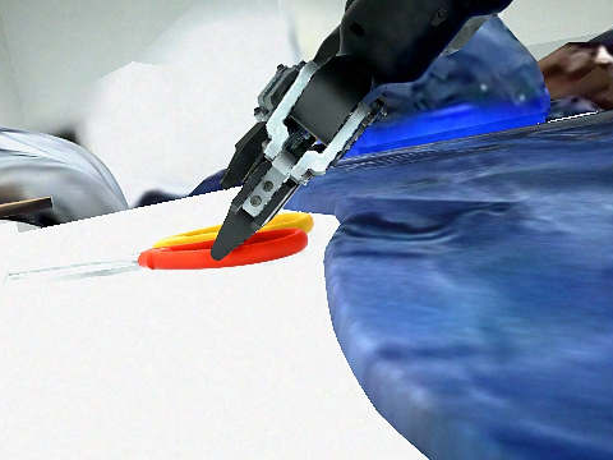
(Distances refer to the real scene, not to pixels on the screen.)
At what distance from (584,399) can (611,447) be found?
0.080 ft

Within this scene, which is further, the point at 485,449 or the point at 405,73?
the point at 405,73

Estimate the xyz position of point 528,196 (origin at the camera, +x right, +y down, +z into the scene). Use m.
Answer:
(0.114, -0.017, 0.450)

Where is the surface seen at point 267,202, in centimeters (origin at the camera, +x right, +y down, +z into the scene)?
(-2.0, -1.4, 44.0)

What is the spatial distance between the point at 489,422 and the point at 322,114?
0.240 m

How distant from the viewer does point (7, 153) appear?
1425 millimetres

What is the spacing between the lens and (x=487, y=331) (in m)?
0.243

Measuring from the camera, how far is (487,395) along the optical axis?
197 mm

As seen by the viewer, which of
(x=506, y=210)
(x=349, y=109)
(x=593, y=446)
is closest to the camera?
(x=593, y=446)

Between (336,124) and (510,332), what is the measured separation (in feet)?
0.606

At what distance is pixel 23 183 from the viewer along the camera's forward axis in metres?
1.291

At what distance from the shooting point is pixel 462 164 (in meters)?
0.633

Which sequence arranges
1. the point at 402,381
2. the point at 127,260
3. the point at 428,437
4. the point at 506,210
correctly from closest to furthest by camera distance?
the point at 428,437 → the point at 402,381 → the point at 506,210 → the point at 127,260

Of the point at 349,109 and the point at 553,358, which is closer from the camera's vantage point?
the point at 553,358

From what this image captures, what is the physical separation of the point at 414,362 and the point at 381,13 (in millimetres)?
222

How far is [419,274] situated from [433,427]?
13.1 centimetres

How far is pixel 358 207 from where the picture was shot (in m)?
0.516

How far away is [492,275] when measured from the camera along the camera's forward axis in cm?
30.3

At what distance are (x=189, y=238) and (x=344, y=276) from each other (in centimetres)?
20.0

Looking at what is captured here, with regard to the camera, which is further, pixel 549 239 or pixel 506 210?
pixel 506 210

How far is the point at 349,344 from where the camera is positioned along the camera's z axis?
0.273 metres

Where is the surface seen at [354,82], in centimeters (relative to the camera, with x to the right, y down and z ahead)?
(2.2, -6.7, 39.6)

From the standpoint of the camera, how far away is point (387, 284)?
0.316 metres
